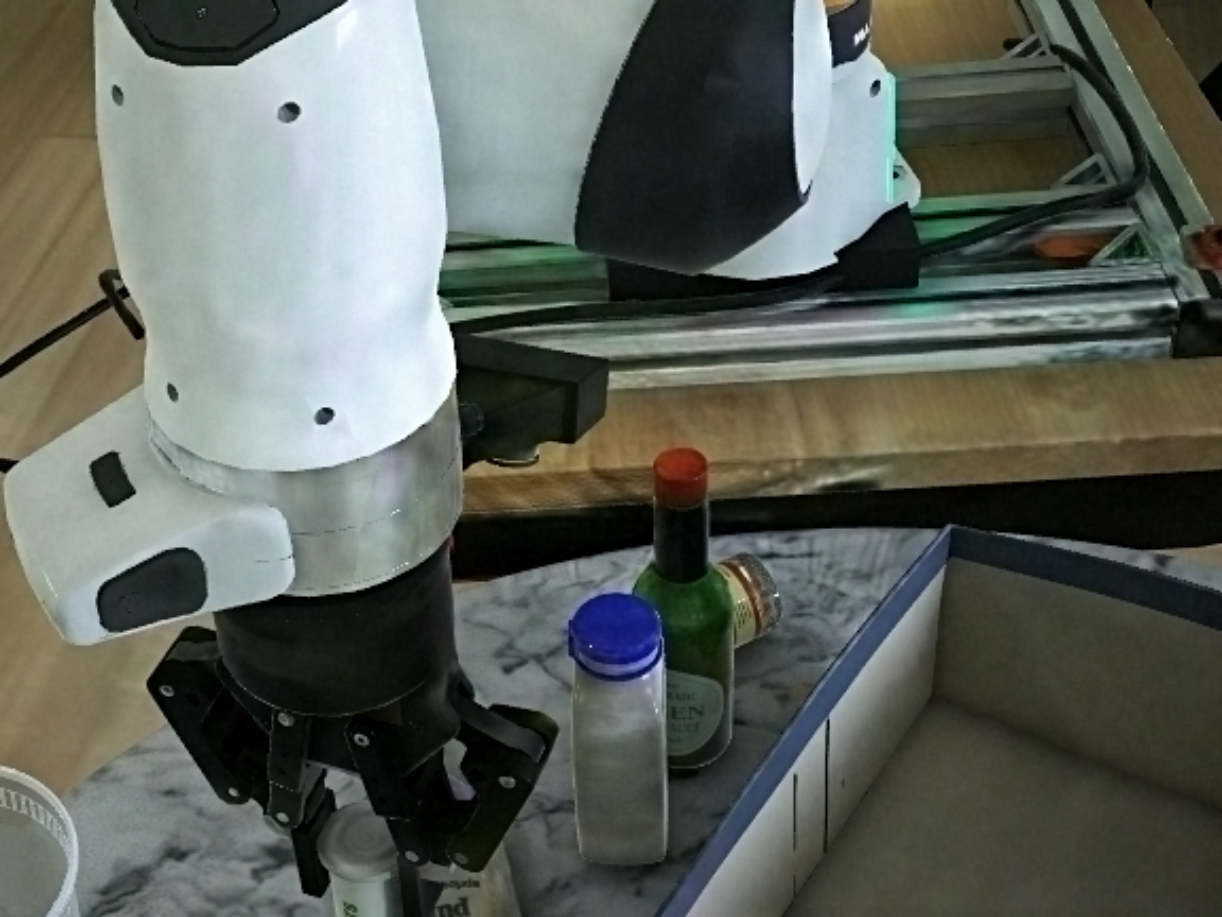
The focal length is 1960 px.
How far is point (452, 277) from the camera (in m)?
1.152
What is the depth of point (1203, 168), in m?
1.223
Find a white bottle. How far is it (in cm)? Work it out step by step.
Position in the image: (601, 756)
Endpoints: (573, 754), (666, 752)
Size in pixels = √((666 − 573)² + (754 − 752)²) = 93 px
Real size ≈ 4.1 cm
Distance = focal length × real size / size in pixels = 1960 × 4.1 / 93 = 86.4 cm
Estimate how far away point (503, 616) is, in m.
1.054
